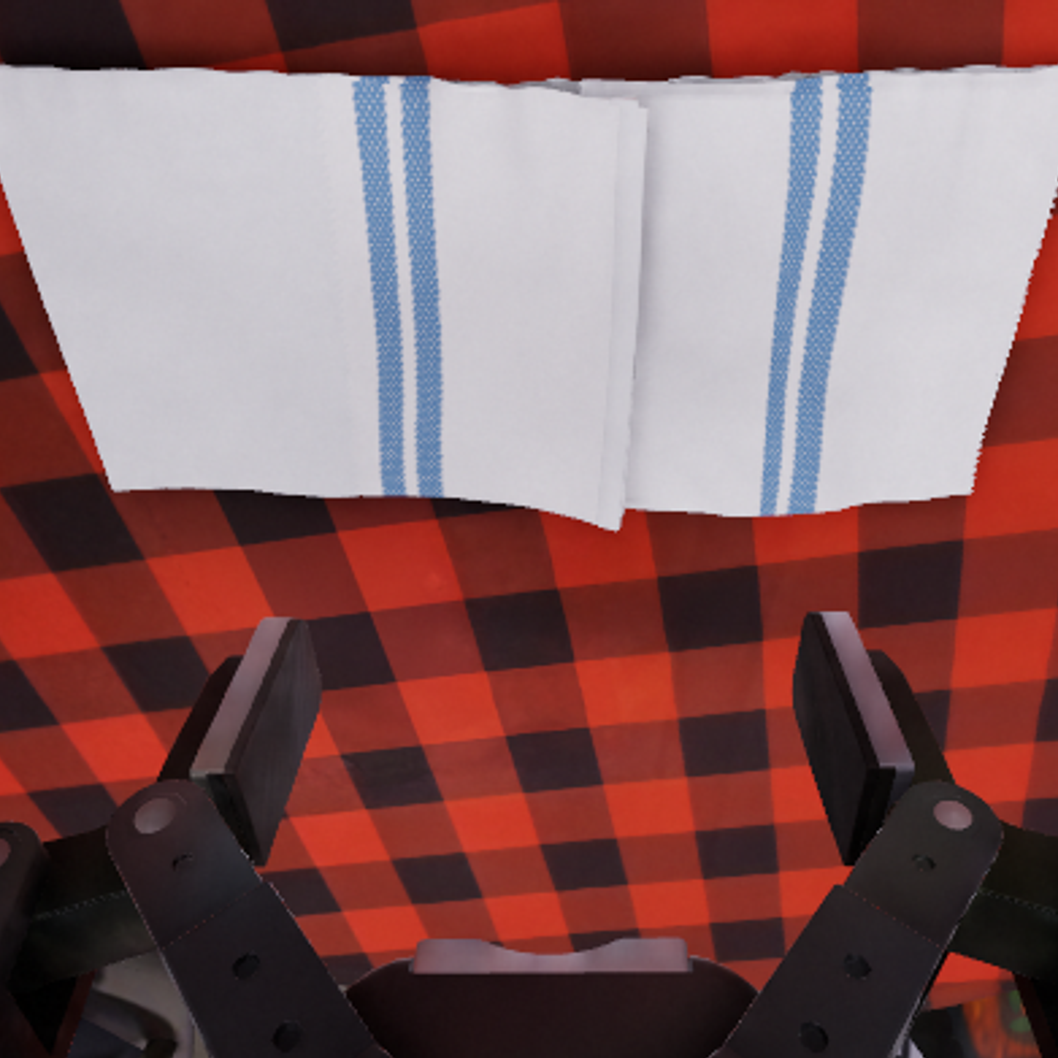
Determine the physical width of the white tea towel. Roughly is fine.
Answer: 13 cm
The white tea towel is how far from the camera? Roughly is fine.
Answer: 27 cm
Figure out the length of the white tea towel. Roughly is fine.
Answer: 31 cm
